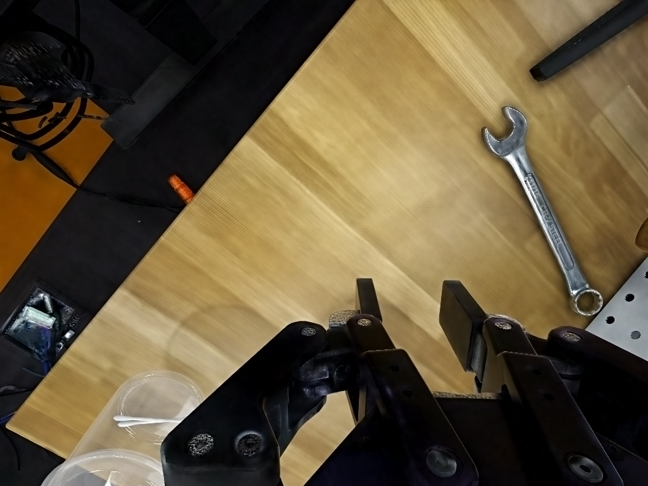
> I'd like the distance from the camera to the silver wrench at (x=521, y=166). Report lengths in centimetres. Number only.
29.8
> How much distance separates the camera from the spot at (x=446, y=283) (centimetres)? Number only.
16.0
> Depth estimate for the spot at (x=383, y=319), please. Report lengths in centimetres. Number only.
33.5
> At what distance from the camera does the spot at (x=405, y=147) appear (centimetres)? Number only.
29.3
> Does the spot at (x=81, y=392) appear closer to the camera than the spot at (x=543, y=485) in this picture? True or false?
False
